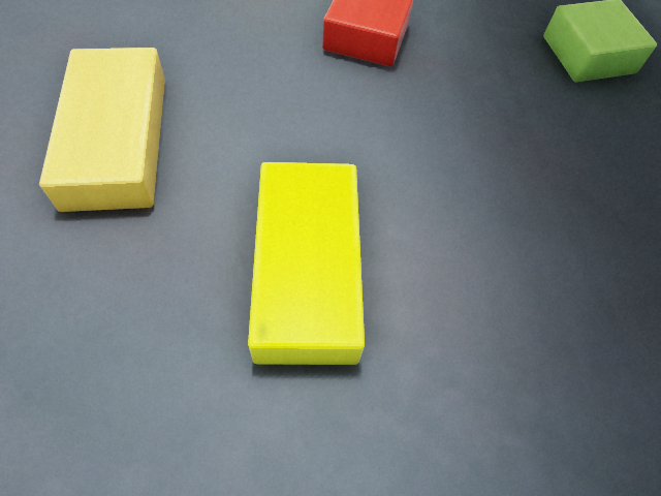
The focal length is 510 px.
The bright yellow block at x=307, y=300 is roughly 3.0 cm across.
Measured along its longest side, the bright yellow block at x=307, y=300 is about 6.2 cm.
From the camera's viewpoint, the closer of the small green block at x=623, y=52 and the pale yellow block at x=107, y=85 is the pale yellow block.
